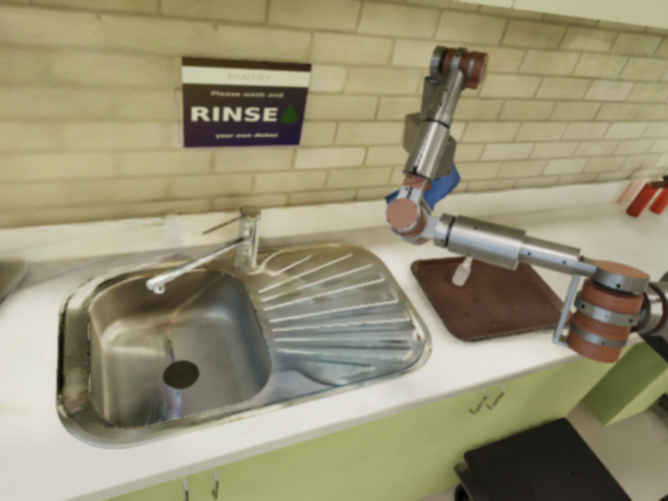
distance from camera to the red squeeze bottle at (641,202)?
A: 0.848 m
B: 1.821 m
B
distance from camera to the chrome tap spout at (188,266)?
A: 0.627 m
B: 1.007 m
B
distance from camera to the steel sink at (320,320)?
A: 8.710 m
B: 1.126 m
C: 2.227 m
D: 4.404 m
B
